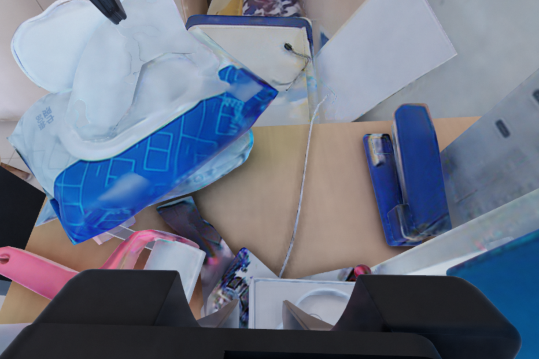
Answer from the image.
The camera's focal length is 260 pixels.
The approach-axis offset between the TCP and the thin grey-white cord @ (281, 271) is six centimetres.
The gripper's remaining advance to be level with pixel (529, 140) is seven centimetres.
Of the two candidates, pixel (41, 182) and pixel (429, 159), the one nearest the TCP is pixel (41, 182).
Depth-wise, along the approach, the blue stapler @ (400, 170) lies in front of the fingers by twelve centimetres.
